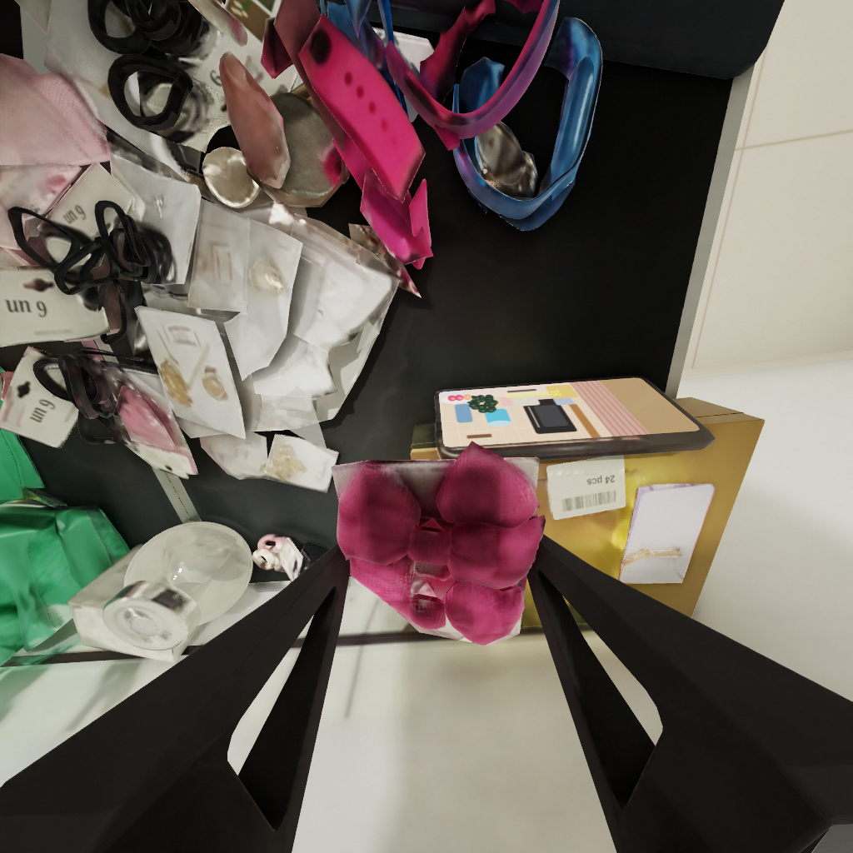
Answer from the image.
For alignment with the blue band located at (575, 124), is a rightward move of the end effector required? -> Yes.
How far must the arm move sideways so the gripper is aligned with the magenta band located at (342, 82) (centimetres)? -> Looks like 3.6 centimetres left.
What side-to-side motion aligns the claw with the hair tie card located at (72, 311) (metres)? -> It comes to 0.224 metres left.
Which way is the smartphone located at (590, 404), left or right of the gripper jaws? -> Right, judging by the image.
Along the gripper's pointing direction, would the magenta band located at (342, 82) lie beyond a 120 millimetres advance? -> No.
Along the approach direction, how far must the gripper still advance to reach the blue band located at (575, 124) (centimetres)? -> Around 8.7 centimetres to go.
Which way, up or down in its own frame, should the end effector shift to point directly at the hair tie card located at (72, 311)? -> Go up.
